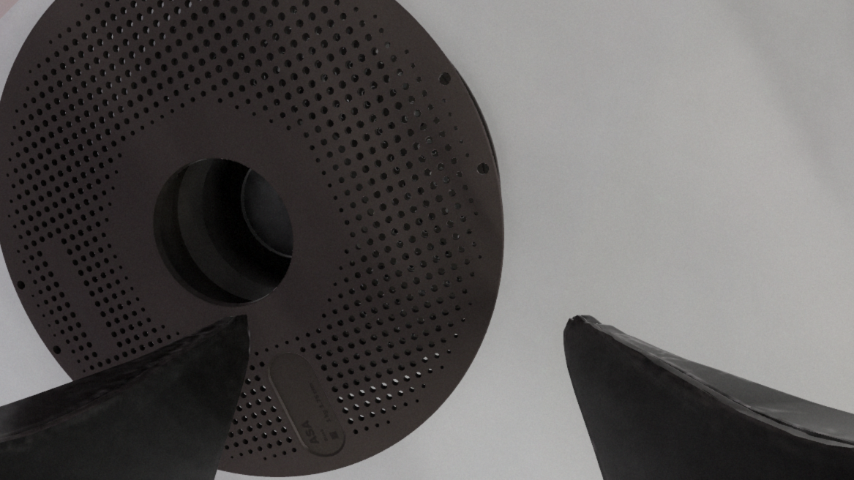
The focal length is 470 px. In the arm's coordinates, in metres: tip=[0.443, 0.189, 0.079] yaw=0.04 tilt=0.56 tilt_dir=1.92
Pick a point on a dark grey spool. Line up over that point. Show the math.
Dark grey spool: at (209, 147)
Going straight down, the gripper lands at: (444, 222)
Offset right in the picture ~ -0.077 m
Offset up in the picture ~ 0.038 m
Picture right, in the arm's axes = (cos(yaw), sin(yaw)) = (cos(0.04), sin(0.04)) = (0.999, 0.040)
Picture up, in the arm's axes = (-sin(yaw), cos(yaw)) = (-0.040, 0.999)
Move = offset right * picture right + offset up * picture up = -0.077 * (0.999, 0.040) + 0.038 * (-0.040, 0.999) = (-0.078, 0.035) m
Goal = tip + move = (0.443, 0.189) + (-0.078, 0.035) = (0.365, 0.224) m
Distance to move = sqrt((-0.078)**2 + 0.035**2) = 0.085 m
Lined up to begin with (within 0.02 m)? 0.085 >= 0.02, so no
